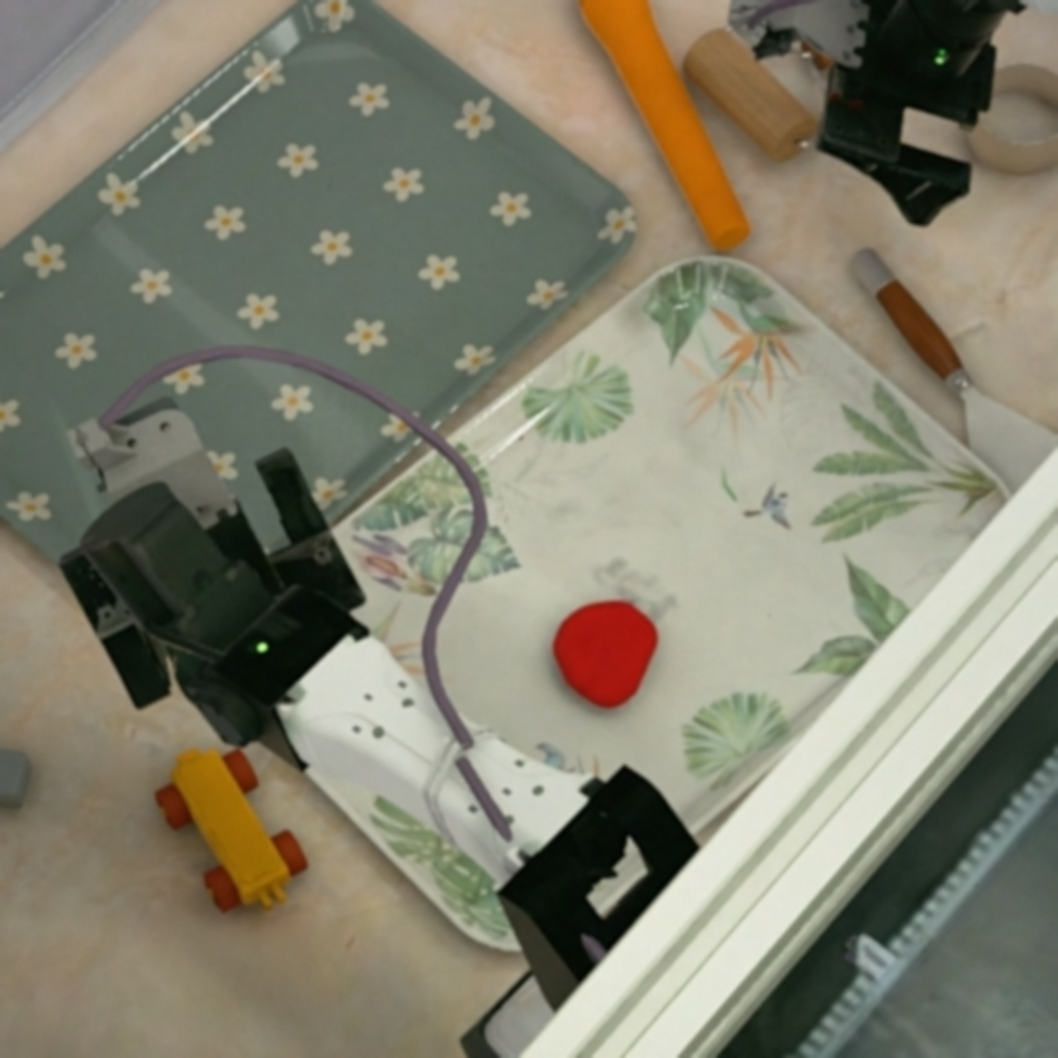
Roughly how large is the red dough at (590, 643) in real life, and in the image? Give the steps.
True size ≈ 6.2 cm
Edges: (557, 629), (647, 669)
Apparent size = sqrt((647 - 557)^2 + (669 - 629)^2) = 98 px
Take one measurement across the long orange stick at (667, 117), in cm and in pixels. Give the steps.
True size ≈ 3.5 cm
Edges: (648, 128), (694, 104)
Apparent size = sqrt((694 - 648)^2 + (128 - 104)^2) = 52 px
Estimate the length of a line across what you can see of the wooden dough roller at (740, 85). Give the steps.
True size ≈ 10.6 cm
Edges: (697, 39), (802, 150)
Apparent size = sqrt((802 - 697)^2 + (150 - 39)^2) = 153 px
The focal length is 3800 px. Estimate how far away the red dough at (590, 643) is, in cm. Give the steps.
Distance = focal length * true size / apparent size = 3800 * 6.2 / 98 = 240.4 cm
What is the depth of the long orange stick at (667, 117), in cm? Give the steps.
Distance = focal length * true size / apparent size = 3800 * 3.5 / 52 = 255.8 cm
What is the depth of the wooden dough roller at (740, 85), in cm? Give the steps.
Distance = focal length * true size / apparent size = 3800 * 10.6 / 153 = 263.3 cm
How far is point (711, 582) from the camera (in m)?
2.402
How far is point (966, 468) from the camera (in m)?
2.422
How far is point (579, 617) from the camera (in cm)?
237.0
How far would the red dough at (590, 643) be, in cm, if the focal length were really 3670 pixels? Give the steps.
Distance = focal length * true size / apparent size = 3670 * 6.2 / 98 = 232.2 cm
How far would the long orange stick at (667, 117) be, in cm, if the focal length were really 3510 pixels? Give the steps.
Distance = focal length * true size / apparent size = 3510 * 3.5 / 52 = 236.2 cm
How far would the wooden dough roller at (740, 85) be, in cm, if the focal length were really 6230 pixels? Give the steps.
Distance = focal length * true size / apparent size = 6230 * 10.6 / 153 = 431.6 cm
